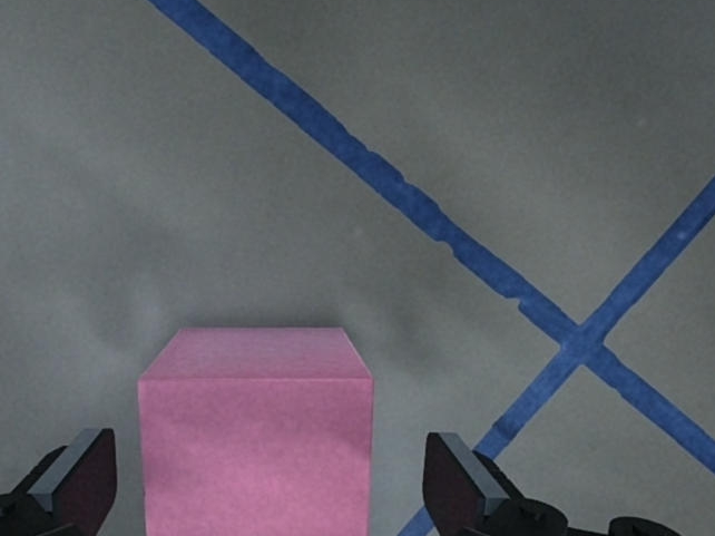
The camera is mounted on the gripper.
Depth to pixel (681,13), please.
About 19.8cm.
Which one is more in the foreground, pixel (605,430) or pixel (312,413)?
Pixel (312,413).
Give me the depth of pixel (264,429).
About 12.6cm.
Straight-line distance, pixel (287,421) to pixel (422,228)?
About 9.1cm.
need distance pixel (681,13) to pixel (264,429)
About 18.8cm.
For this photo, is pixel (422,228) or pixel (287,421) closer to the camera?
Pixel (287,421).
